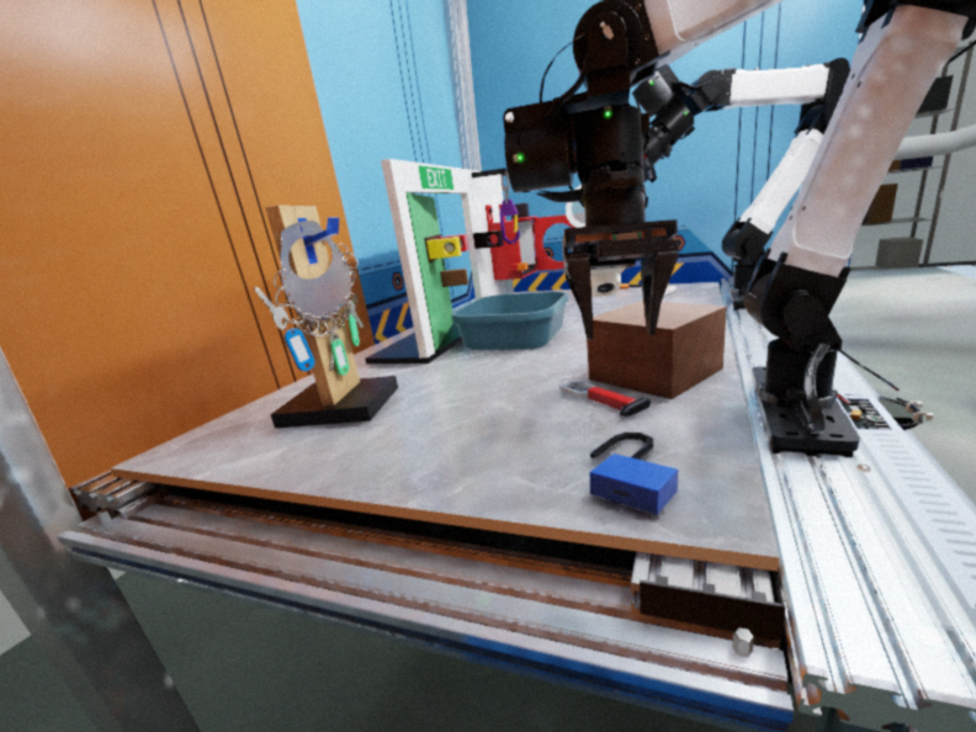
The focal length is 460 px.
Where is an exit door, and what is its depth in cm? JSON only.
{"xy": [404, 210], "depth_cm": 72.8}
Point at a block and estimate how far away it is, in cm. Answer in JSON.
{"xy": [626, 348], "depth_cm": 58.5}
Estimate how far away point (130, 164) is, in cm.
59.7
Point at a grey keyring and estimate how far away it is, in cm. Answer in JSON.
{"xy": [314, 300], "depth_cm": 55.5}
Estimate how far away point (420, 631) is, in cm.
34.5
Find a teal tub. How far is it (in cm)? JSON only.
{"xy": [523, 319], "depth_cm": 78.7}
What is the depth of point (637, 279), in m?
1.392
